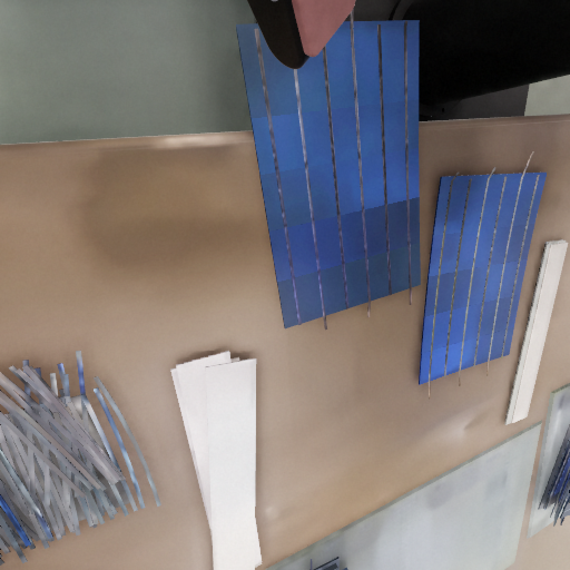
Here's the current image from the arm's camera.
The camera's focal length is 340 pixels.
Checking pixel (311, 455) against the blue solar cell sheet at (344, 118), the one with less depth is the blue solar cell sheet at (344, 118).
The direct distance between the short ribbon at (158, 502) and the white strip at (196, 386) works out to 76 millimeters.
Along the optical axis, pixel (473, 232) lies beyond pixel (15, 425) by 88 millimeters.
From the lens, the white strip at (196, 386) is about 195 millimeters away.
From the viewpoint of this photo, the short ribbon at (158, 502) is 204 millimeters away.
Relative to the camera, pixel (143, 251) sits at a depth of 168 millimeters.
